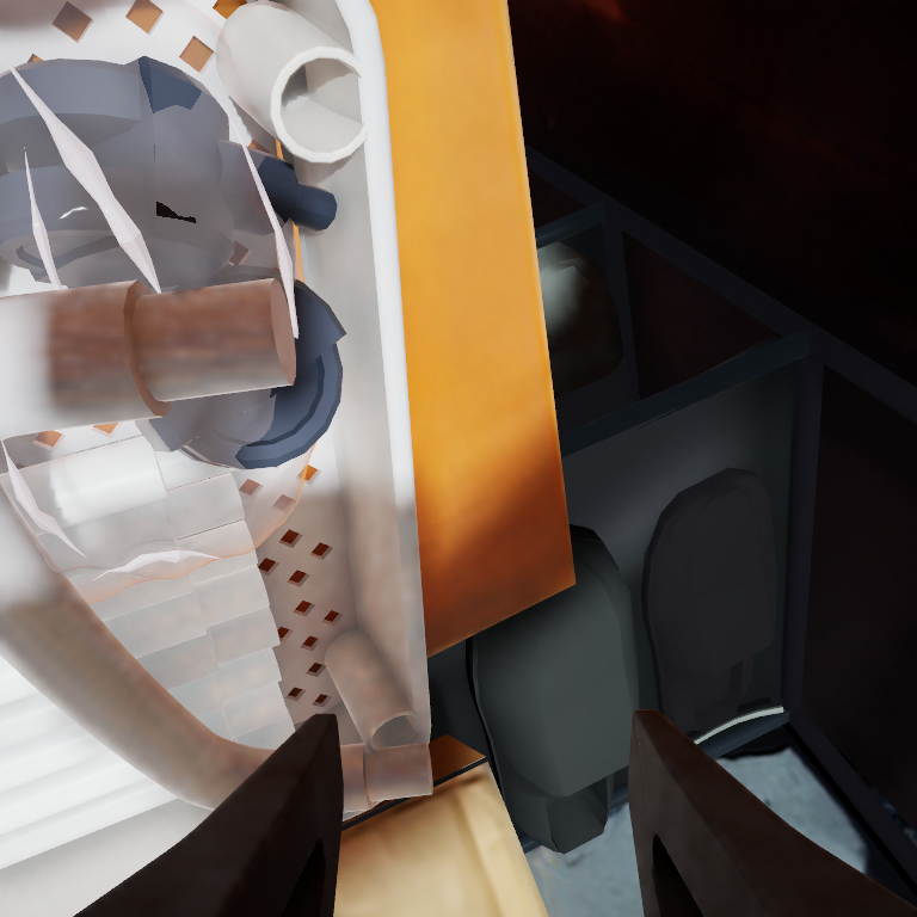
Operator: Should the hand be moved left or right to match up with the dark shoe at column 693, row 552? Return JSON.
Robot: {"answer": "right"}
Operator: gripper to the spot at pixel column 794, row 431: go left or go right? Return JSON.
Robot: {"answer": "right"}
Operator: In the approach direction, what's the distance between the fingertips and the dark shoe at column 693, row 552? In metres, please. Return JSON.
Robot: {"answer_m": 0.294}
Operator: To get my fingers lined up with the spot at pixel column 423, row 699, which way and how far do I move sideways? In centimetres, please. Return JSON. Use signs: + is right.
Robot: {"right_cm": -1.6}
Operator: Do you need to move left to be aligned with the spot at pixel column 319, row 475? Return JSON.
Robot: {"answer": true}
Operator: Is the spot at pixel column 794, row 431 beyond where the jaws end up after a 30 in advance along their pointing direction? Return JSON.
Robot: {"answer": false}
